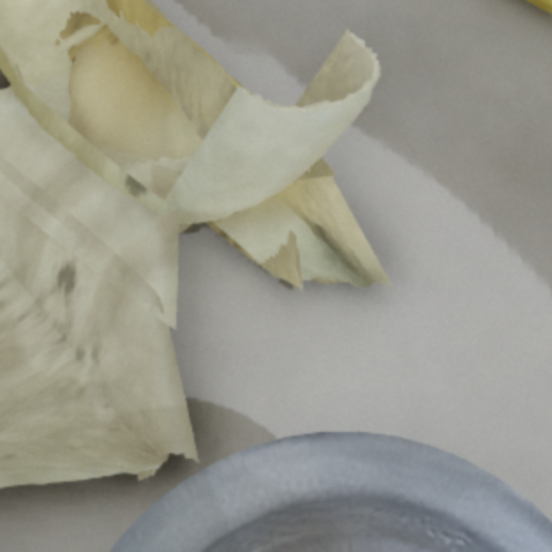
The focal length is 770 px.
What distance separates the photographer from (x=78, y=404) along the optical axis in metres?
0.205

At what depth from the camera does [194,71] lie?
0.224 m

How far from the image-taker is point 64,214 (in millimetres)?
209

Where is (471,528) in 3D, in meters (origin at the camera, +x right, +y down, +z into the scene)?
(0.029, 0.037, 0.114)

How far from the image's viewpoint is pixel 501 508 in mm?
114

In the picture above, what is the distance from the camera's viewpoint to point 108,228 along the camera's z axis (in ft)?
0.681

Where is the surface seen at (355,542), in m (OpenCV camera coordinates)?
(0.012, 0.038, 0.113)

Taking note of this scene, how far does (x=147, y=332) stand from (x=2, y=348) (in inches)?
1.82

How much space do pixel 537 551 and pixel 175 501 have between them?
0.176ft

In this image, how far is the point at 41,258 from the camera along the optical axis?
21.7cm

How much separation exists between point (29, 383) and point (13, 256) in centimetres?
3.9

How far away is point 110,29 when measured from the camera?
0.824 ft

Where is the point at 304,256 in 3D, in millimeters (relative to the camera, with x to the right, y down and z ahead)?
(8, -6, 227)

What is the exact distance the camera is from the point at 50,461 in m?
0.191

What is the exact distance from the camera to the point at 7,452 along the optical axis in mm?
194
